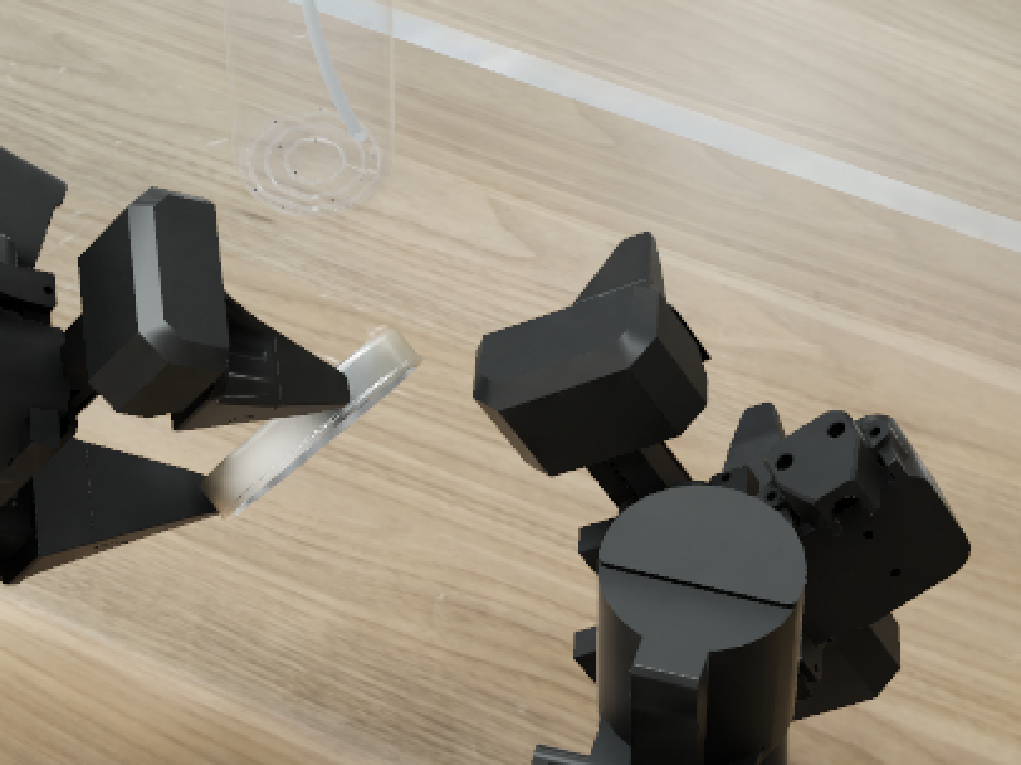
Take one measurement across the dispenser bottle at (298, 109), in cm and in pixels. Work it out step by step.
True size ≈ 6.7 cm
Edge pixels: (231, 109), (394, 109)
Apparent size = 394 - 231 = 163 px
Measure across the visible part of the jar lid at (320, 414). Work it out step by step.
True size ≈ 8.4 cm
Edge pixels: (211, 502), (409, 343)
Apparent size = √((409 - 211)² + (502 - 343)²) = 254 px
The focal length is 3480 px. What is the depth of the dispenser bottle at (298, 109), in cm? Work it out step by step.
Depth = focal length × true size / apparent size = 3480 × 6.7 / 163 = 143.0 cm
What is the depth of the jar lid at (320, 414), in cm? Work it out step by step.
Depth = focal length × true size / apparent size = 3480 × 8.4 / 254 = 115.1 cm
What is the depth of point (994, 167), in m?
1.498
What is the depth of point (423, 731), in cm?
130.4
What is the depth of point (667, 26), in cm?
154.8
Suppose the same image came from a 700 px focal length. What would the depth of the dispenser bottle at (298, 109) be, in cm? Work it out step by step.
Depth = focal length × true size / apparent size = 700 × 6.7 / 163 = 28.8 cm
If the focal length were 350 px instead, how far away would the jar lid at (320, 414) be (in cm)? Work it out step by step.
Depth = focal length × true size / apparent size = 350 × 8.4 / 254 = 11.6 cm
